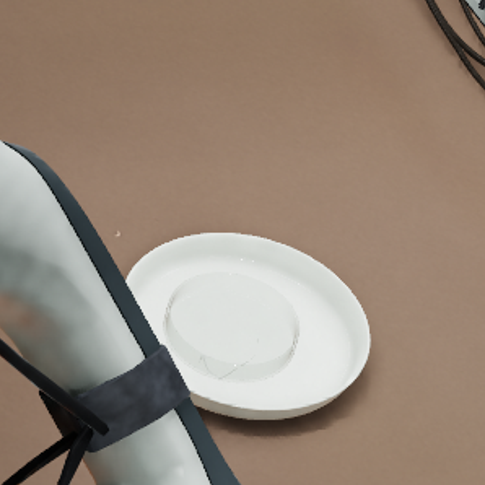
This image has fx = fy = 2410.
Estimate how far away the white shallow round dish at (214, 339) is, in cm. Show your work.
Actual size: about 10.1 cm
Opposite edges: (166, 311), (296, 343)
Apparent size = sqrt((296 - 166)^2 + (343 - 311)^2) = 134 px
Distance from the camera = focal length * actual size / apparent size = 2410 * 10.1 / 134 = 181.6 cm
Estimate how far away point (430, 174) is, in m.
1.981
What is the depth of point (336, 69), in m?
2.053
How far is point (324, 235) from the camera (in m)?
1.889
